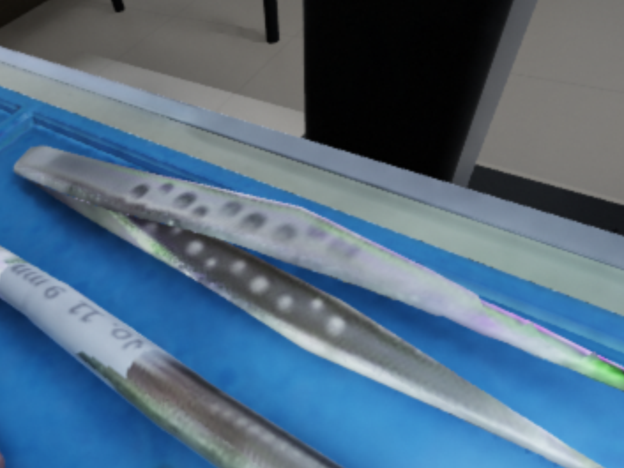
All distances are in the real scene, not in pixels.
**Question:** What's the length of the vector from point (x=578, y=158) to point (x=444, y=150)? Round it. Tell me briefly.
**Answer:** I'd say 41 inches.

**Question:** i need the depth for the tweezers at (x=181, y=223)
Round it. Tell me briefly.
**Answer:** Roughly 3 inches.

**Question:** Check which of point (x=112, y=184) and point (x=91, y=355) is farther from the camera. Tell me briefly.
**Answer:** Point (x=112, y=184) is more distant.

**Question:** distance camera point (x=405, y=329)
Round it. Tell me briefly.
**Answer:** Somewhere near 3 inches.

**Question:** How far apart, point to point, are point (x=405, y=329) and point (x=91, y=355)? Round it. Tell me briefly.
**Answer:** Straight line: 2 inches.

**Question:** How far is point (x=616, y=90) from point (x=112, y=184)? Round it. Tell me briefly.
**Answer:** roughly 64 inches

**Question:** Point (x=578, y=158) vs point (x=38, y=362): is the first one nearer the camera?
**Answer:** no

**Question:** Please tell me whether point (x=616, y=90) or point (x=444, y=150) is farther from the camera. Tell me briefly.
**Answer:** The more distant is point (x=616, y=90).

